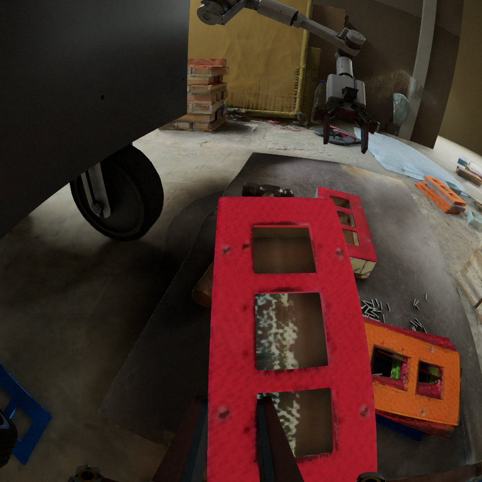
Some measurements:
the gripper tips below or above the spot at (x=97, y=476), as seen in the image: Above.
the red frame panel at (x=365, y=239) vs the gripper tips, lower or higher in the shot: Higher.
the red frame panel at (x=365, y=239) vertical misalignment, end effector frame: Up: 10.5 centimetres.
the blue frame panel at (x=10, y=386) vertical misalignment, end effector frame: Down: 9.3 centimetres.
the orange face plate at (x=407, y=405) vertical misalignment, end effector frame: Down: 4.9 centimetres.
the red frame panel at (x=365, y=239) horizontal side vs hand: Right.
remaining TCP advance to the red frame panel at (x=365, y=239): 21.6 centimetres.
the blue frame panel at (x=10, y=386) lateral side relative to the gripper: Left.
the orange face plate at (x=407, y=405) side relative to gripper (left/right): Right.
